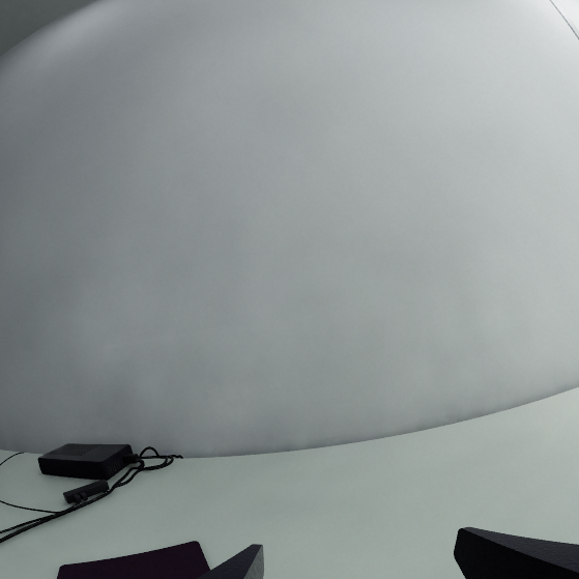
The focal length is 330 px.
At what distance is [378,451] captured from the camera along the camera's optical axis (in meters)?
0.612

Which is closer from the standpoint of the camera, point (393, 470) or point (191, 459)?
point (393, 470)

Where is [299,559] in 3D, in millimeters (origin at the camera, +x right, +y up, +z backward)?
(11, -318, -301)

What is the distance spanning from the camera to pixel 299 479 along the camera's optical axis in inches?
21.23

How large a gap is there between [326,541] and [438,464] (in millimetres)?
269

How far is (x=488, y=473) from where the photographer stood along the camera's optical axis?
40.6cm

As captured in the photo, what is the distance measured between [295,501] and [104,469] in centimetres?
43.4

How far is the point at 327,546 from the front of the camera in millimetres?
322

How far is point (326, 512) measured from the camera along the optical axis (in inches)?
16.08

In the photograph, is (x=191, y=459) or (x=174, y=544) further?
(x=191, y=459)

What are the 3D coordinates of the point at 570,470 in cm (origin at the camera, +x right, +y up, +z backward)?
(43.1, -26.1, -32.1)

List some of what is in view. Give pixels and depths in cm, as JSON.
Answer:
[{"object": "black power adapter box", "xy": [90, 467], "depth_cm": 56.8}]

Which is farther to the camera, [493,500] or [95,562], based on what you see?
[493,500]

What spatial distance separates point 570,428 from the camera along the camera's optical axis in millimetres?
452

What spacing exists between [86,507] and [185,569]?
304mm

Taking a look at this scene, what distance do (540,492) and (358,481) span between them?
0.304 m

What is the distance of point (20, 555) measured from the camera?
255 mm

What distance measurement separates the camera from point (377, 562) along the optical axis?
0.272 m
